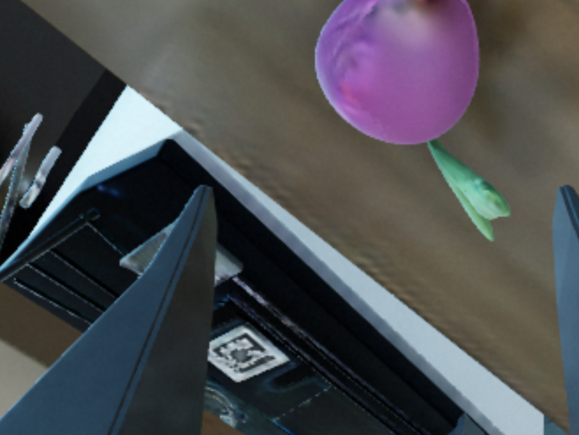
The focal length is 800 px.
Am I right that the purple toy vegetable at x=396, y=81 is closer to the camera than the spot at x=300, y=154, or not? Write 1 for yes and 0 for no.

1

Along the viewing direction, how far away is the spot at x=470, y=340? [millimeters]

377

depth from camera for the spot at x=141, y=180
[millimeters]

556

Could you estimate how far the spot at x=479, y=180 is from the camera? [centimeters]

23.5

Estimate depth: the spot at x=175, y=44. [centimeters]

28.9

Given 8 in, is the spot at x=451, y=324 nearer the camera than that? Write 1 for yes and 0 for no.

0

